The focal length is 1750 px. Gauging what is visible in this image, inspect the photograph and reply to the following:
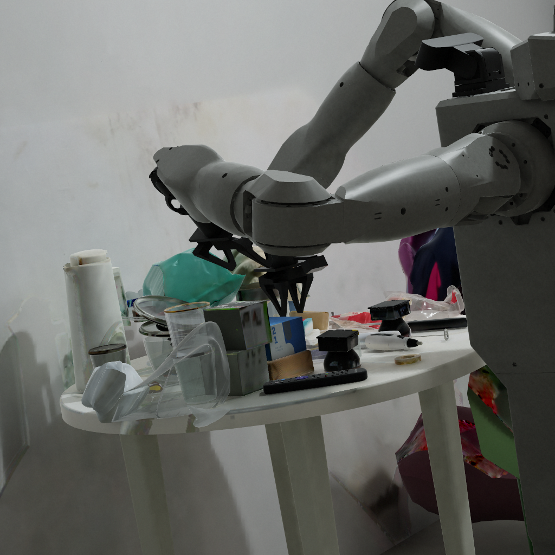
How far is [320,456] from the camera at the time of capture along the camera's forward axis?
3.174 metres

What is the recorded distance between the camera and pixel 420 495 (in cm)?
426.6

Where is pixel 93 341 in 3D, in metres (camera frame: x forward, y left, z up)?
(3.446, 0.362, -0.125)

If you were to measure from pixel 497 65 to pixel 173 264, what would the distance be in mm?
899

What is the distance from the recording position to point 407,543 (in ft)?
15.136

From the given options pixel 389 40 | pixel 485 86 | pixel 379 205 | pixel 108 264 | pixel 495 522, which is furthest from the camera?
pixel 495 522

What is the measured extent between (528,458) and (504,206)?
446 millimetres

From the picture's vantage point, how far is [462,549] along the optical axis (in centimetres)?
351.8

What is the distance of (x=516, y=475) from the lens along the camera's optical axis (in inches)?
149.43

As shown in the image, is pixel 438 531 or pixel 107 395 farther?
pixel 438 531

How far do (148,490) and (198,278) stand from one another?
0.441m

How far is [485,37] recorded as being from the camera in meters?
3.176

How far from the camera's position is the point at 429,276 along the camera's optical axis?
12.566ft

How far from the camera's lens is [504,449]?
12.567 feet

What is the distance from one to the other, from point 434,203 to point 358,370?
0.615m

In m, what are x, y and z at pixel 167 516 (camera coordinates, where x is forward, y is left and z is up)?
(3.477, 0.218, -0.474)

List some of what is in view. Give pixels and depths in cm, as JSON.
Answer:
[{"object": "white plastic bag", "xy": [107, 386], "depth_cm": 305.0}, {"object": "black gadget", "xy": [342, 346], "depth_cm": 322.2}, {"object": "black handle", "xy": [419, 327], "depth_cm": 352.3}]

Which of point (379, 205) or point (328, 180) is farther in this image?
point (328, 180)
